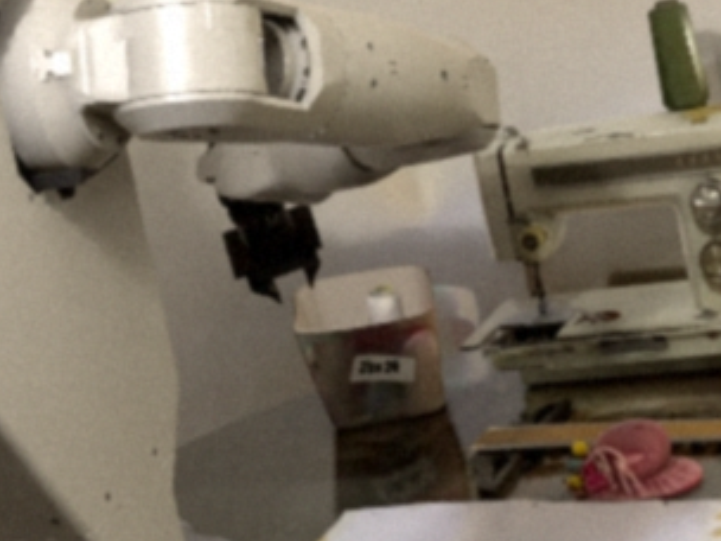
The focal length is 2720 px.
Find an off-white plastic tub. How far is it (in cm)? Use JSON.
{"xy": [392, 373], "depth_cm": 297.1}
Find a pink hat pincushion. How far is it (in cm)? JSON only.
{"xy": [634, 456], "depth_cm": 257.5}
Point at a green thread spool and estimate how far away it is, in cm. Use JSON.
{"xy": [670, 43], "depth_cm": 287.1}
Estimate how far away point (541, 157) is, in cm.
290.3
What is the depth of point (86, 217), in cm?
220.4
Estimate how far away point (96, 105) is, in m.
2.079
